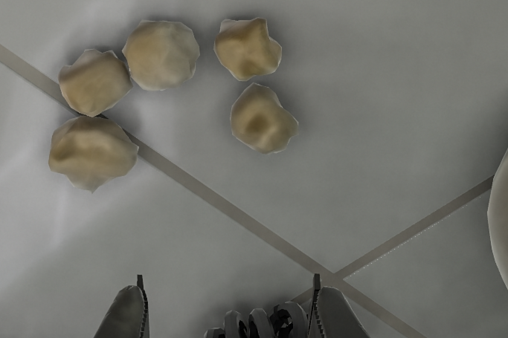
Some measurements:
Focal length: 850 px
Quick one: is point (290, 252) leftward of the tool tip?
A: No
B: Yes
A: No
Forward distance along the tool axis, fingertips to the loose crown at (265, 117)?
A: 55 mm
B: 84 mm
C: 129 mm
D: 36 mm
D: 36 mm
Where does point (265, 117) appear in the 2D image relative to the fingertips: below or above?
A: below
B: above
B: above
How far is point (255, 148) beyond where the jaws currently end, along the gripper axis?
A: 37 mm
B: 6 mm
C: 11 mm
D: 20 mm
A: 37 mm
